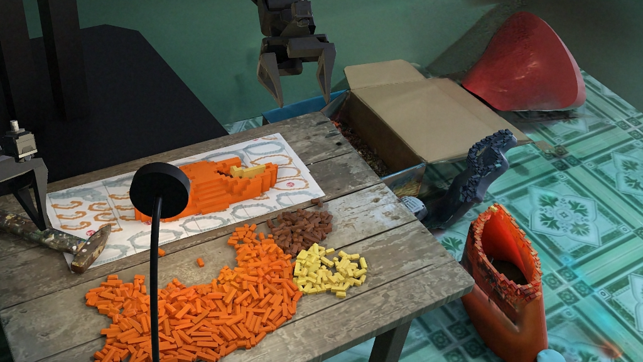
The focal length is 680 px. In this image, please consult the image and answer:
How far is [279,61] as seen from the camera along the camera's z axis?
1080 mm

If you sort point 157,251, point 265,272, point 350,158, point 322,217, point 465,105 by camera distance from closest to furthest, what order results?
1. point 157,251
2. point 265,272
3. point 322,217
4. point 350,158
5. point 465,105

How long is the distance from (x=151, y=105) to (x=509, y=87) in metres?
1.098

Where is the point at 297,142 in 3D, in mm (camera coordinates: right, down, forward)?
(-46, -73, 1314)

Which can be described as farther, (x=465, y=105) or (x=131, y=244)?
(x=465, y=105)

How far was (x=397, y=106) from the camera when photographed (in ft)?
6.068

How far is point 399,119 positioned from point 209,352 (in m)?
1.015

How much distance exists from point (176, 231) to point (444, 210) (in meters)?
0.759

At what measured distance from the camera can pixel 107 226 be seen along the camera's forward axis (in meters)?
1.062

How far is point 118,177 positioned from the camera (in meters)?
1.179

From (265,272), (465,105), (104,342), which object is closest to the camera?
(104,342)

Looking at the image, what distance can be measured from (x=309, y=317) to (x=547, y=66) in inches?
56.17

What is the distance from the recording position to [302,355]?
3.149 ft

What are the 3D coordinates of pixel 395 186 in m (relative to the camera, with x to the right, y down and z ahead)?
(0.179, 0.014, 1.646)

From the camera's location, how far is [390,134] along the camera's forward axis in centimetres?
175.9

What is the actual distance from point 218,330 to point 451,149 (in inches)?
37.11

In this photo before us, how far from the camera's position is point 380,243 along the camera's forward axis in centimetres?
114.1

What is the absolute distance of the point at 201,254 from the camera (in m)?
1.075

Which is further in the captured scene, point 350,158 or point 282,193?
point 350,158

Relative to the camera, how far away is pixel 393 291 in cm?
106.6

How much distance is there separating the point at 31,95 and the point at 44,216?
0.567 m

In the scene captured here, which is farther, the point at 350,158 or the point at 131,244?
the point at 350,158

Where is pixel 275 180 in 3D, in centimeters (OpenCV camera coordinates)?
(-8.2, -0.2, 121.0)
